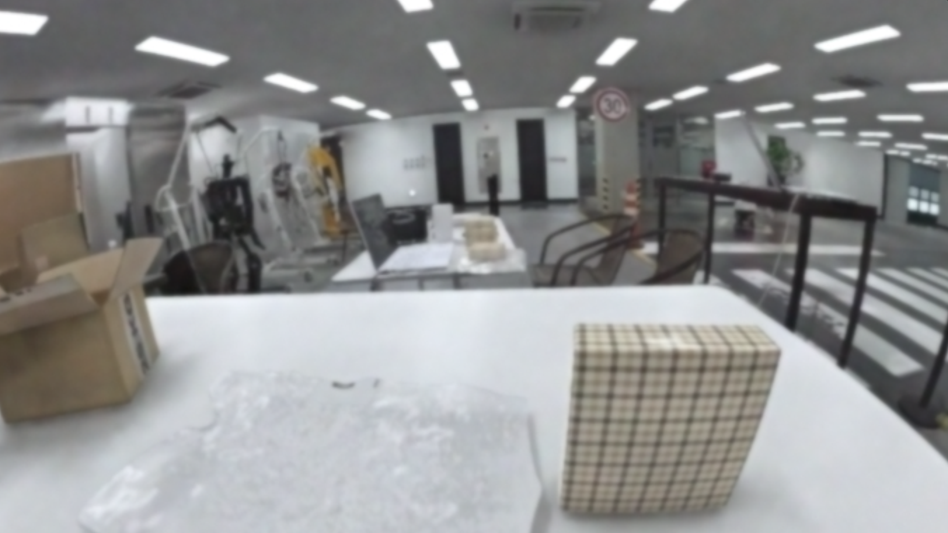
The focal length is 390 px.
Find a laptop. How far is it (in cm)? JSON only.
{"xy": [366, 215], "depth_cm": 119.8}
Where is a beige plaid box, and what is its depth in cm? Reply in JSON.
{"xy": [689, 407], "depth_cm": 15.1}
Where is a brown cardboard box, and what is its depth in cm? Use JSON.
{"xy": [61, 342], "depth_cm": 23.3}
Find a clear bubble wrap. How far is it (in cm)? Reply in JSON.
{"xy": [327, 500], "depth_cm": 18.1}
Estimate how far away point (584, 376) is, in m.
0.158
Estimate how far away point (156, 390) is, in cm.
31.5
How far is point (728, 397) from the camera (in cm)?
14.5
